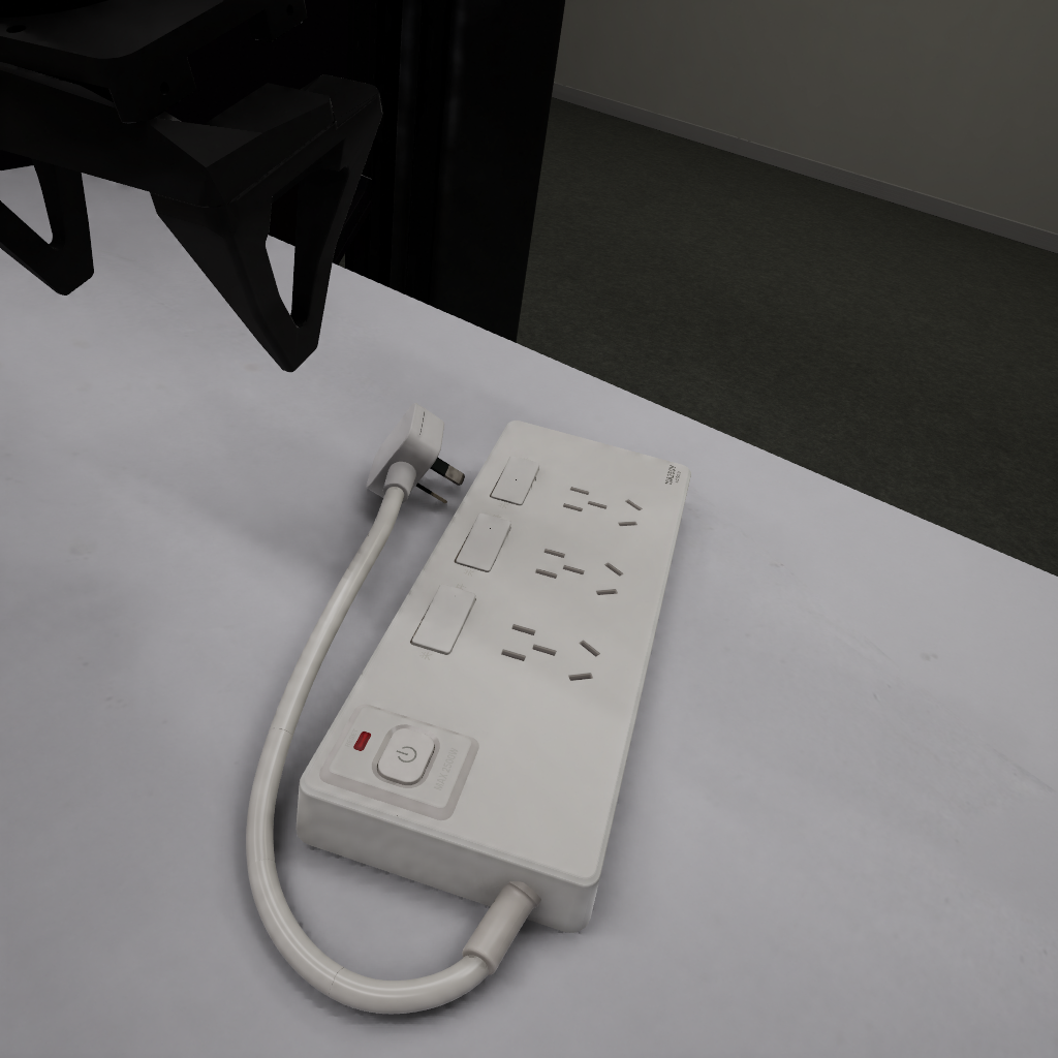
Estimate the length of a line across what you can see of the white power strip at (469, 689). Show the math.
Real span ~ 8.7 cm
Opposite edges: (366, 665), (633, 728)
Apparent span = sqrt((633 - 366)**2 + (728 - 665)**2) = 274 px
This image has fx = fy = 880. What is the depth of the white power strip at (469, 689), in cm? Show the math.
Depth = focal length * real span / apparent span = 880 * 8.7 / 274 = 27.9 cm
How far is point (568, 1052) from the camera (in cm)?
22.4
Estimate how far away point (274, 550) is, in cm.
35.7
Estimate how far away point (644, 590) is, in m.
0.329
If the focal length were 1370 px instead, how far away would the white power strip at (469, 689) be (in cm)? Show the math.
Depth = focal length * real span / apparent span = 1370 * 8.7 / 274 = 43.5 cm
